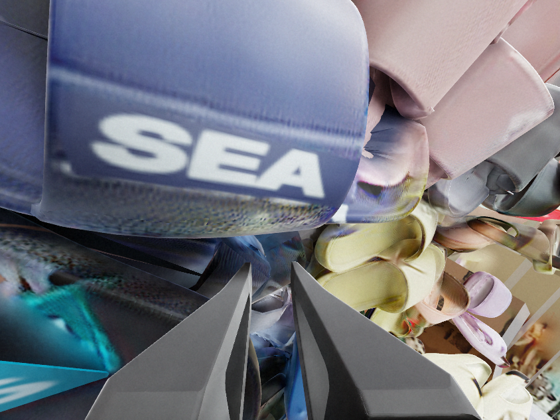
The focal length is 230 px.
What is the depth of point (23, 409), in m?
0.089
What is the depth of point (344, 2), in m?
0.081
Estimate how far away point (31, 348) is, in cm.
8.6
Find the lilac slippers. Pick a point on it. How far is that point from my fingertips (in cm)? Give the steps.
Where the fingertips would meet: pixel (271, 273), depth ≈ 11.7 cm
Lilac slippers: pixel (498, 298), depth ≈ 50.5 cm
Forward = object depth - fingertip depth = 50.5 - 11.7 = 38.8 cm
Right of the fingertips ≈ 50.9 cm
Down from the fingertips ≈ 16.8 cm
Total distance = √(forward² + right² + down²) = √(38.8² + 50.9² + 16.8²) = 66.2 cm
